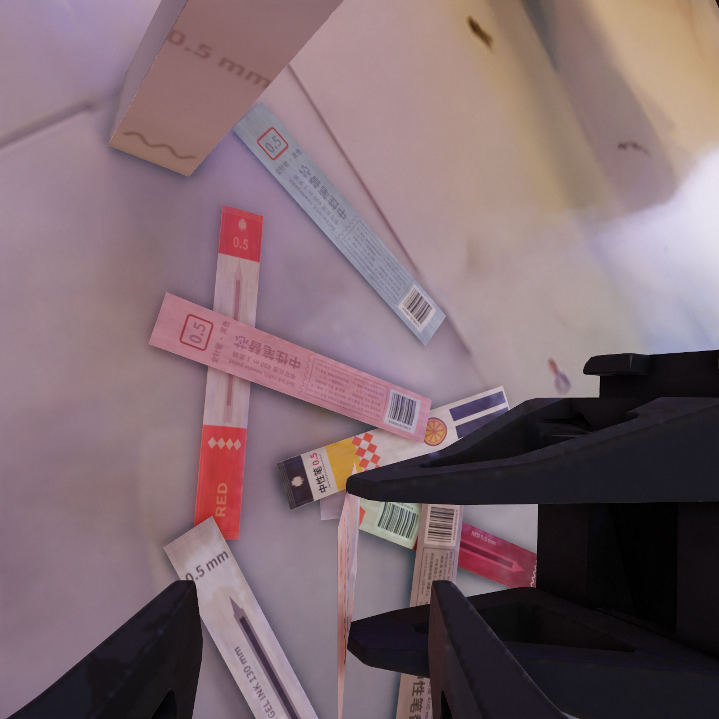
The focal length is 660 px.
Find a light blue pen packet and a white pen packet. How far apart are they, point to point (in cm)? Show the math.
Light blue pen packet: at (360, 243), depth: about 39.7 cm
White pen packet: at (223, 614), depth: about 32.0 cm
Difference in the image plane: about 20.5 cm
Depth difference = 39.7 - 32.0 = 7.7 cm
Straight-line distance = sqrt(difference in the image plane^2 + depth difference^2) = sqrt(20.5^2 + 7.7^2) = 21.9 cm
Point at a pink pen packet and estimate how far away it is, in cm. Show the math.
Location: (403, 410)
Edge pixels: (285, 393), (302, 347)
Apparent size = sqrt((302 - 285)^2 + (393 - 347)^2) = 49 px
True size: about 2.8 cm
Depth = focal length * true size / apparent size = 660 * 2.8 / 49 = 37.7 cm
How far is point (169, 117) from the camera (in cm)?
29.5
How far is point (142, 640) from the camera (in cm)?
7.8
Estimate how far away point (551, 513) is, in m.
0.188
